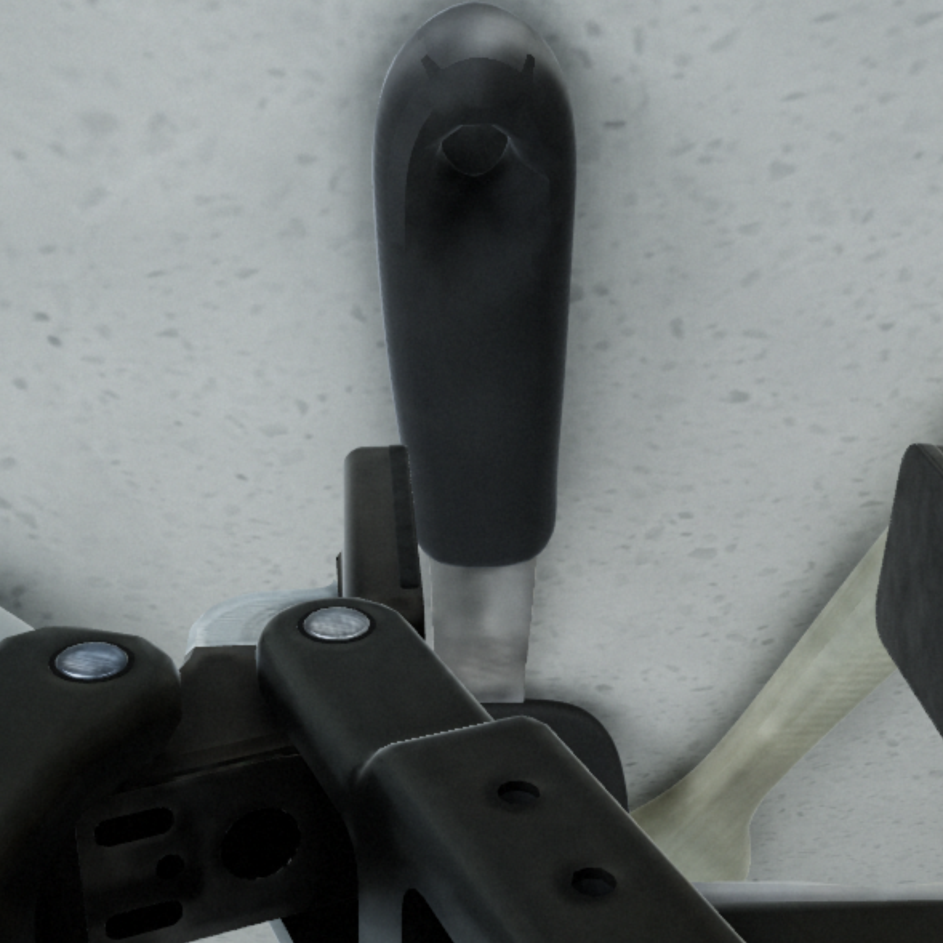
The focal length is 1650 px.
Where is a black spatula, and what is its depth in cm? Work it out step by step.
Pixel: (495, 465)
Edges: (395, 419), (561, 406)
Apparent size = sqrt((561 - 395)**2 + (419 - 406)**2) = 167 px
Real size ~ 2.6 cm
Distance = focal length * real size / apparent size = 1650 * 2.6 / 167 = 25.7 cm
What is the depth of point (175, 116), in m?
0.222
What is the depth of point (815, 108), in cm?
22.7
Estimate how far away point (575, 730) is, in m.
0.363
